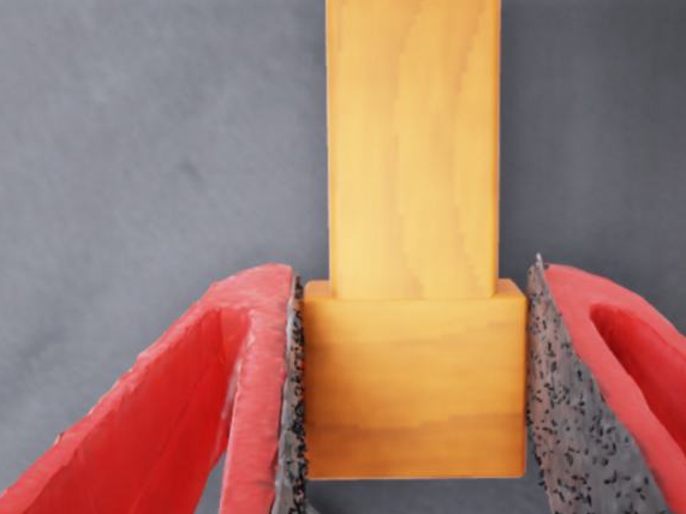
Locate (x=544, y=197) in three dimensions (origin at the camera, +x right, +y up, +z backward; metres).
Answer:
(0.025, 0.007, -0.127)

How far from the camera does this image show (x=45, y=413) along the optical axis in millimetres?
134

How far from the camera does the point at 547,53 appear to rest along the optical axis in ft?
0.404

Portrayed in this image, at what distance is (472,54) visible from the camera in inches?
3.20

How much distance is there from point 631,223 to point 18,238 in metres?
0.077

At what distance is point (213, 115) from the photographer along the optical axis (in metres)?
0.125

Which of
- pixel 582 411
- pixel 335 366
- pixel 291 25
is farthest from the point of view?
pixel 291 25

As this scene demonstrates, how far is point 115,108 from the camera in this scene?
0.125 metres

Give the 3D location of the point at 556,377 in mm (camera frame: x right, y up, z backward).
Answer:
(15, -9, -72)

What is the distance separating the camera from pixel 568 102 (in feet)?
0.408

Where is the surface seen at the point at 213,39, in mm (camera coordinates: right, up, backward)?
(-16, 26, -123)

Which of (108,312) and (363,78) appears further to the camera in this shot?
(108,312)

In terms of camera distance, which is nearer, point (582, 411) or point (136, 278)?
point (582, 411)

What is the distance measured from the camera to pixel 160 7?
0.402ft

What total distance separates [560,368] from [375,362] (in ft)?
0.063

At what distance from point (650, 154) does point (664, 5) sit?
1.8 centimetres

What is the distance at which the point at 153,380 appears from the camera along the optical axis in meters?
0.067

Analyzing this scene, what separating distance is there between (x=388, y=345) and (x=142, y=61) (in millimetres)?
57

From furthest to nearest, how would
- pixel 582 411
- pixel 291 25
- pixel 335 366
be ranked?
pixel 291 25 > pixel 335 366 > pixel 582 411

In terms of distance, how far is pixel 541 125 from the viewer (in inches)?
4.92

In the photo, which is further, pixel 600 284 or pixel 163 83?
pixel 163 83

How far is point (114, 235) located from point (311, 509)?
0.143 ft

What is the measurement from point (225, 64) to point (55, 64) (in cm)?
2.1
